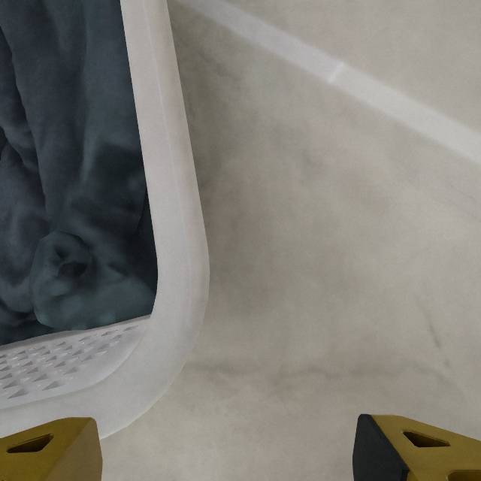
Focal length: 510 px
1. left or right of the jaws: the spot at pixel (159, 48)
Left.
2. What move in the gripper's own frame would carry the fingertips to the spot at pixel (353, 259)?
5.4 cm right, then 2.9 cm down, then 12.9 cm forward.
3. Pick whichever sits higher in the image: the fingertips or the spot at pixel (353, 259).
The spot at pixel (353, 259).
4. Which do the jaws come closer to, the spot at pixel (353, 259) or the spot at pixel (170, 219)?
The spot at pixel (170, 219).
